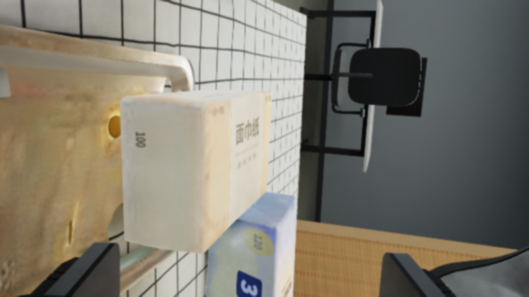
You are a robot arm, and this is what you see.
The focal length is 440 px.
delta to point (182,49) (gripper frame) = left by 69 millimetres / up by 90 millimetres / forward by 308 millimetres
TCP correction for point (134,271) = left by 96 millimetres / down by 91 millimetres
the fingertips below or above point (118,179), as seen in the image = below
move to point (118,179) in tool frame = left by 107 millimetres / down by 17 millimetres / forward by 203 millimetres
